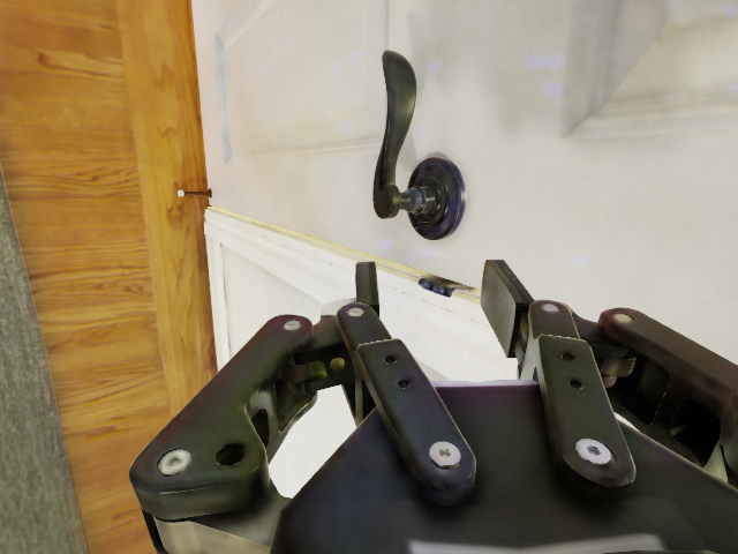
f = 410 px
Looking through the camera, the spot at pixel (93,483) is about 42.6 inches away.
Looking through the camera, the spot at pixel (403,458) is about 2.9 inches away.
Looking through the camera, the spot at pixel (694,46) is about 7.1 inches away.
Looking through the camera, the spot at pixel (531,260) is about 10.2 inches away.
